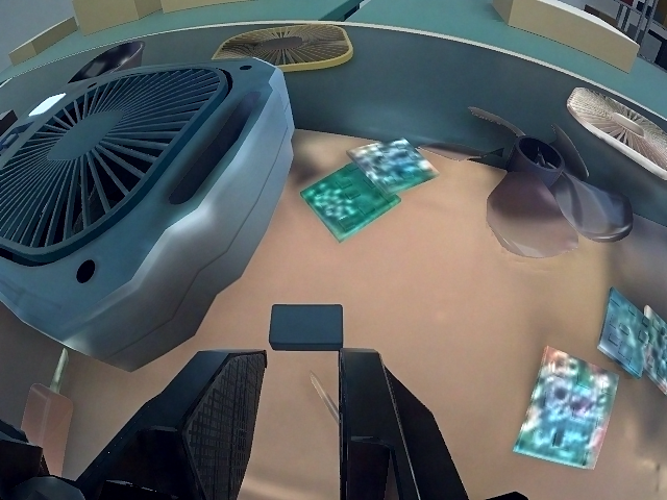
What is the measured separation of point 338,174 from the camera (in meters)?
0.178

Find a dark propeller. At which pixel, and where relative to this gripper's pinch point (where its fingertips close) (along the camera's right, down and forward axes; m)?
(552, 178), offset (0.139, -0.069, 0.075)

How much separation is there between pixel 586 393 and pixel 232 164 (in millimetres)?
174

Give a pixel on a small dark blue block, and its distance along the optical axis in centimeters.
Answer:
(292, 333), 8.4 centimeters

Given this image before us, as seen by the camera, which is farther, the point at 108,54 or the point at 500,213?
the point at 108,54

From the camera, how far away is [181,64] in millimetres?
188

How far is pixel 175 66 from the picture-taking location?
187 millimetres

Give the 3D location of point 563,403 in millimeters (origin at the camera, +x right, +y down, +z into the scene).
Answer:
(94, 63, 100)

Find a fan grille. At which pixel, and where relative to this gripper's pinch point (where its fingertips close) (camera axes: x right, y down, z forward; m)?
[329, 50], offset (0.003, -0.232, 0.205)

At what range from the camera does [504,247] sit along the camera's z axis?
148mm

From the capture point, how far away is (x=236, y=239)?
0.126 meters

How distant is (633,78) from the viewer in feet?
1.312

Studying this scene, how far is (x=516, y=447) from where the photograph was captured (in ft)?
0.305

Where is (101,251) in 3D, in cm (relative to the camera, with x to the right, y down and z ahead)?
(-7.9, 0.1, 9.1)

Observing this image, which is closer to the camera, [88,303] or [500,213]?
[88,303]

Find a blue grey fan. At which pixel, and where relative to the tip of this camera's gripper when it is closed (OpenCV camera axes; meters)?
(186, 198), offset (-0.049, -0.046, 0.027)

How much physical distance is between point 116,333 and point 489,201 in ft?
0.606

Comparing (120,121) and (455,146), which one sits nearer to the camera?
(120,121)

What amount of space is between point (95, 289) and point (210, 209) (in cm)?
4.7

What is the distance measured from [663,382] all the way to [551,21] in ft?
2.154

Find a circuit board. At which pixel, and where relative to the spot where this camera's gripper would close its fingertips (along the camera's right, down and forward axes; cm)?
[388, 172], offset (3.7, -6.9, 8.6)

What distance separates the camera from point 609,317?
12.0 cm
